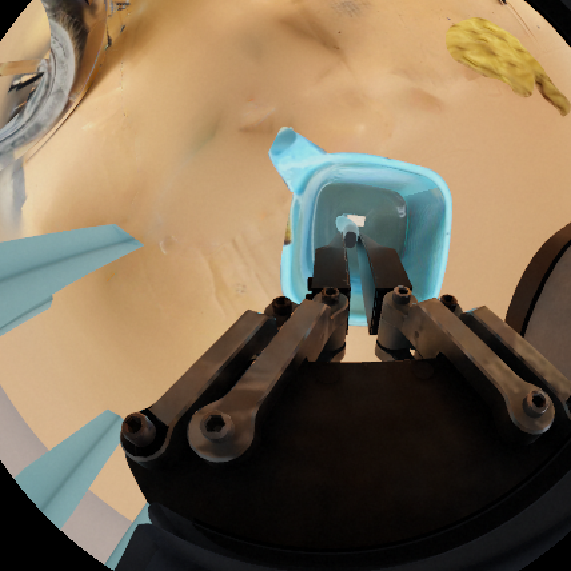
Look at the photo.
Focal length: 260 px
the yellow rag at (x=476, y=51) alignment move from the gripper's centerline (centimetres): right: 22.4 / up: 20.9
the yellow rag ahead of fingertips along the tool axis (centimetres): 27.0
